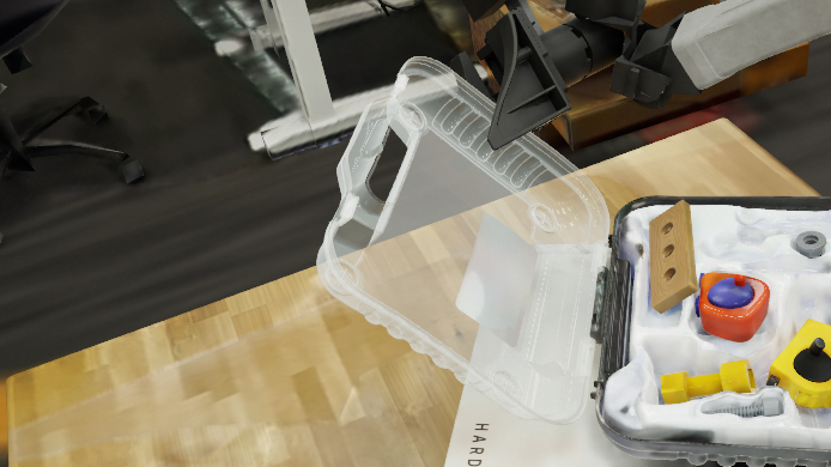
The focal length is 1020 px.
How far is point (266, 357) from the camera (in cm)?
108.1
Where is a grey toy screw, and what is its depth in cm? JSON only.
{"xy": [766, 407], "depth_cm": 72.3}
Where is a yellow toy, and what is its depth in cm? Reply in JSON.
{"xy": [825, 353], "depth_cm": 76.1}
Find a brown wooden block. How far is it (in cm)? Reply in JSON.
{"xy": [675, 261], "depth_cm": 85.7}
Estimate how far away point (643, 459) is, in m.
0.774
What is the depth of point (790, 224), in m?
0.888
